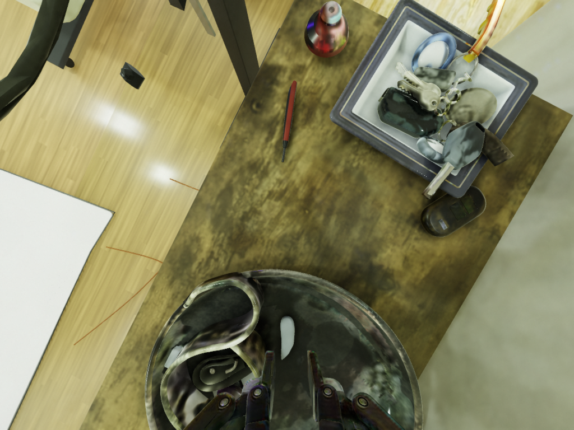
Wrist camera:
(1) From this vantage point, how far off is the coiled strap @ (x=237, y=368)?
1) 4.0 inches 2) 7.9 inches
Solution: 2)
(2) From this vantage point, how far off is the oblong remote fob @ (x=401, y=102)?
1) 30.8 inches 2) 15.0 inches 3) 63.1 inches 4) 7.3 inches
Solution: 4)
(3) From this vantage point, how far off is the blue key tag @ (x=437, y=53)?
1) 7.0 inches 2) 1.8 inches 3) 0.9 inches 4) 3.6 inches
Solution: 1)
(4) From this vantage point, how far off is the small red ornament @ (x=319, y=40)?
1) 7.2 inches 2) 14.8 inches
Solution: 1)
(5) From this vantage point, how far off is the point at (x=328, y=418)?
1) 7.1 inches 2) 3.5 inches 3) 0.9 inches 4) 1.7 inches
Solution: 2)
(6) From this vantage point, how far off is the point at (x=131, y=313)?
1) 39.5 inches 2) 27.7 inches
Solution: 1)
